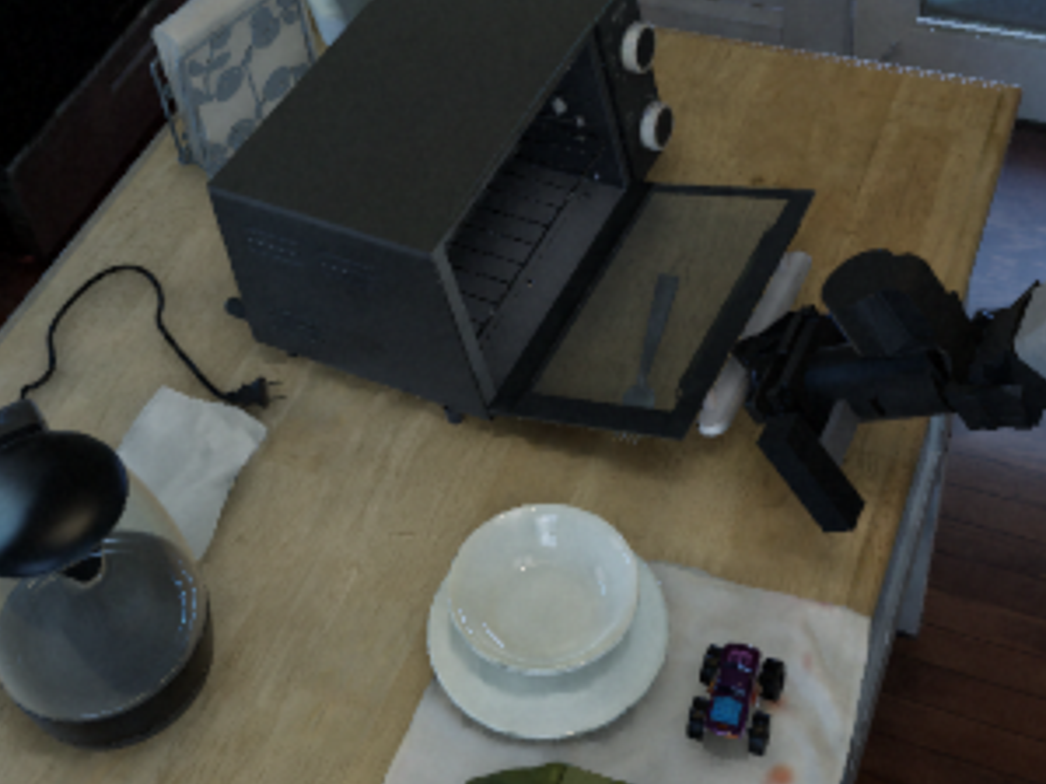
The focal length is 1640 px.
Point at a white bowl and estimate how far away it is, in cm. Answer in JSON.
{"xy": [575, 565], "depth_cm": 120.7}
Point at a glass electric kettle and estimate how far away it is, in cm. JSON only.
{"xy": [134, 642], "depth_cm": 109.2}
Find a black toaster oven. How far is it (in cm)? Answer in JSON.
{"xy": [456, 99], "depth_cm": 132.5}
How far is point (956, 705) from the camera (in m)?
2.070
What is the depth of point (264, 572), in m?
1.258
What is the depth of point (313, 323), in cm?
134.3
